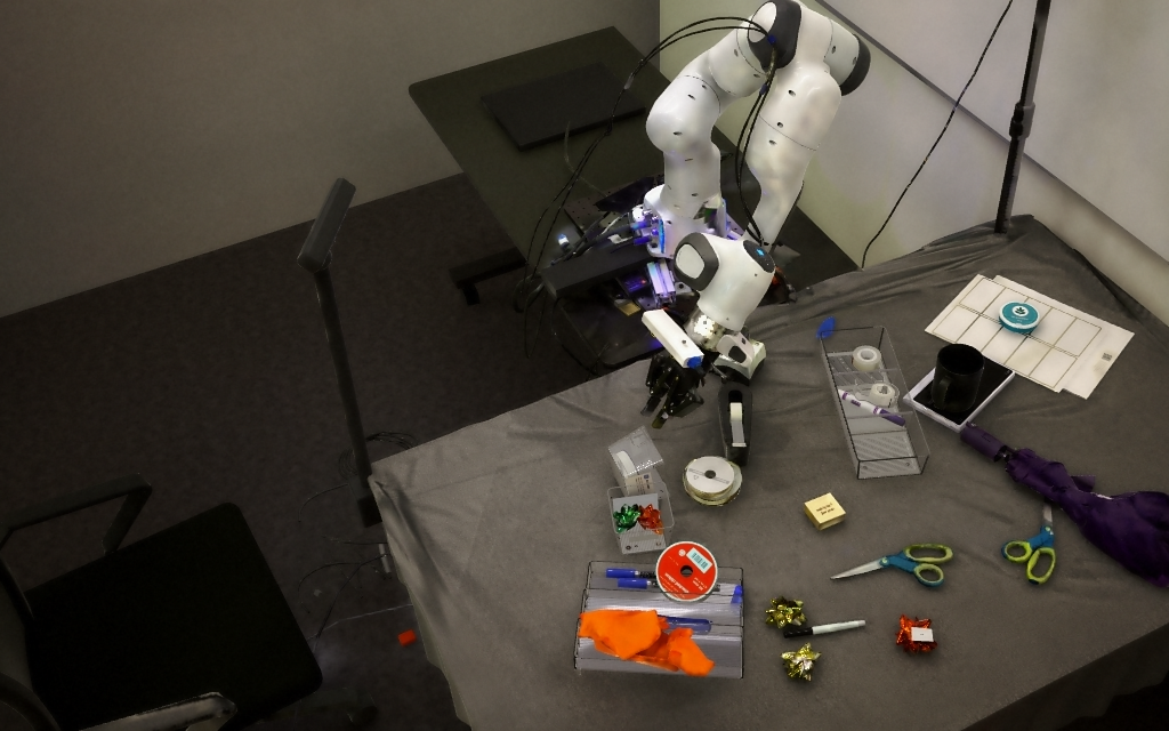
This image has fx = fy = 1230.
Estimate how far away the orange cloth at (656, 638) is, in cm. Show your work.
Physical size ~ 18.2 cm
Edges: (581, 620), (699, 649)
Apparent size = sqrt((699 - 581)**2 + (649 - 620)**2) = 122 px
Distance from the camera = focal length * physical size / apparent size = 1230 * 18.2 / 122 = 183.5 cm
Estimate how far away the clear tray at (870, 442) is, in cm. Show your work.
Physical size ~ 13.5 cm
Edges: (836, 412), (908, 391)
Apparent size = sqrt((908 - 836)**2 + (412 - 391)**2) = 75 px
Distance from the camera = focal length * physical size / apparent size = 1230 * 13.5 / 75 = 221.4 cm
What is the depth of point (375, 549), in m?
3.01
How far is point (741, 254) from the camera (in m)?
2.01
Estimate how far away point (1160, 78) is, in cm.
220.7
